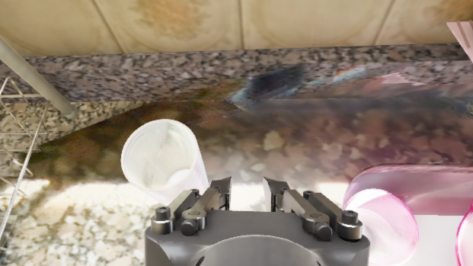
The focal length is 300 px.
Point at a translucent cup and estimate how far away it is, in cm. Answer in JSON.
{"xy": [162, 160], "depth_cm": 33.5}
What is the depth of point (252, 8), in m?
0.311
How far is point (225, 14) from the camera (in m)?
0.319
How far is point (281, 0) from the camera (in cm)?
30.1
